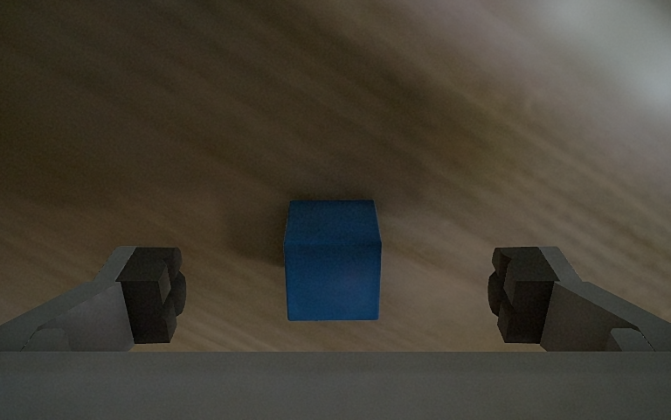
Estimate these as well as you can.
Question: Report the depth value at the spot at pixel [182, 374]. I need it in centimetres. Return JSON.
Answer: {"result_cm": 7.9}

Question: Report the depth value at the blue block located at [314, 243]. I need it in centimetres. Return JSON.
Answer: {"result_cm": 13.8}

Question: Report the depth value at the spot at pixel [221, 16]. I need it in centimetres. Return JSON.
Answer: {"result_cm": 13.7}

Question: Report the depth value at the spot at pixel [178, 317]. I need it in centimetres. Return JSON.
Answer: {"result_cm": 18.1}

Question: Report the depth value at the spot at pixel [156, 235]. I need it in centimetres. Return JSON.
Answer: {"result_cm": 16.7}

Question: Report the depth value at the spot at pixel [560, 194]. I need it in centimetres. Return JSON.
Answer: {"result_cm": 16.2}

